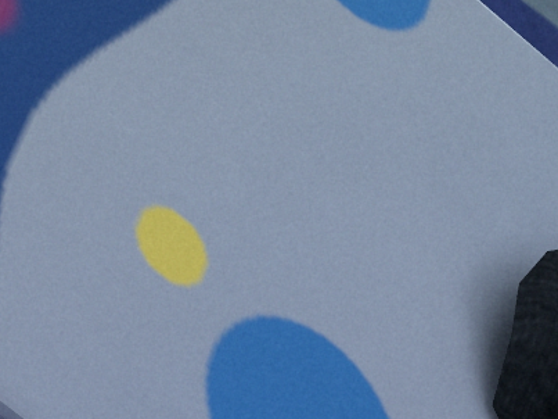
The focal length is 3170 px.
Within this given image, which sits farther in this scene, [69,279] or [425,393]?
[425,393]

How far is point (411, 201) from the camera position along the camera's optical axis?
466 millimetres

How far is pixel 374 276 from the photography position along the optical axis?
45.2cm

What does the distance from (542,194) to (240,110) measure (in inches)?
2.40

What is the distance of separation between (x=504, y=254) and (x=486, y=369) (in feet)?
0.077

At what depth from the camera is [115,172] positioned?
42.6 cm

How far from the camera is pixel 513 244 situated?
477mm

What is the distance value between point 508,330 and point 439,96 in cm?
4.0

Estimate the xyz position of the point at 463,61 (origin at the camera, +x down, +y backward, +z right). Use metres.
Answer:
(-0.023, -0.492, 0.029)

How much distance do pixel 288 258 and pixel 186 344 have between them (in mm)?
28

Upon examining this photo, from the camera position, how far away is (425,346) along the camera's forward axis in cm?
45.2

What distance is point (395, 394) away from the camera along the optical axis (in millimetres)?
442

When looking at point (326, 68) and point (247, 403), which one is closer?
point (247, 403)

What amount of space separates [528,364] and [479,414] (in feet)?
0.033

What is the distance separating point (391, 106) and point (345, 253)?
33 millimetres

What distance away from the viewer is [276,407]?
1.393 feet

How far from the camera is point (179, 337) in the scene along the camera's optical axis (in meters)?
0.419

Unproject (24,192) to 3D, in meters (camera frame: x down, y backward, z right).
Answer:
(-0.002, -0.413, -0.033)

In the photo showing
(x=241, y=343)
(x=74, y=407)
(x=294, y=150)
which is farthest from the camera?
(x=294, y=150)

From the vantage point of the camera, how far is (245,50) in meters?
0.458

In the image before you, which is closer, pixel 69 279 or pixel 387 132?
pixel 69 279

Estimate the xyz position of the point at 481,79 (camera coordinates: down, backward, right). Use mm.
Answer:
(-20, -492, 31)

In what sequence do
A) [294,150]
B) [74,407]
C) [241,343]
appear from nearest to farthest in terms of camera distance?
[74,407] < [241,343] < [294,150]
